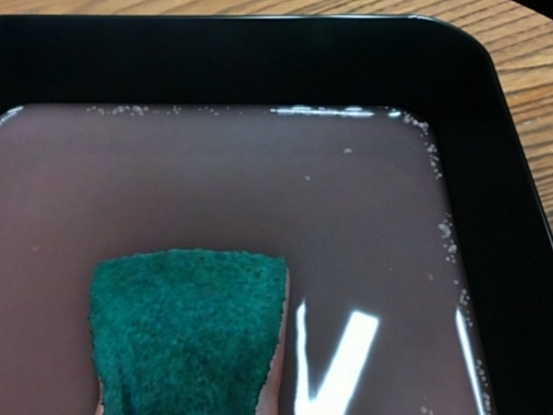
camera depth of the spot at (382, 76) - 18 centimetres
estimated 3D distance, the spot at (354, 402) to the spot at (357, 219) - 6 centimetres
the spot at (357, 219)-the green sponge at (218, 362) closer to camera - the green sponge at (218, 362)
the spot at (535, 345) depth value - 11 centimetres
measured distance the spot at (375, 15) to the green sponge at (218, 362) - 13 centimetres
